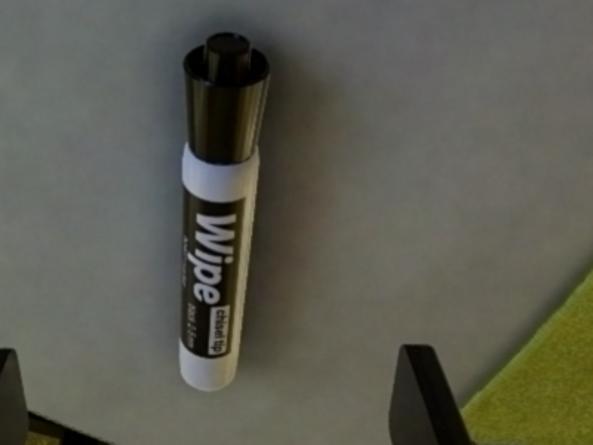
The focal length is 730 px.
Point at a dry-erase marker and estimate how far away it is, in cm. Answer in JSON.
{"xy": [229, 214], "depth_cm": 17.8}
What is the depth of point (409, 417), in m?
0.12
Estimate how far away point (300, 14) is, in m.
0.16
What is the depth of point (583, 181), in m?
0.20
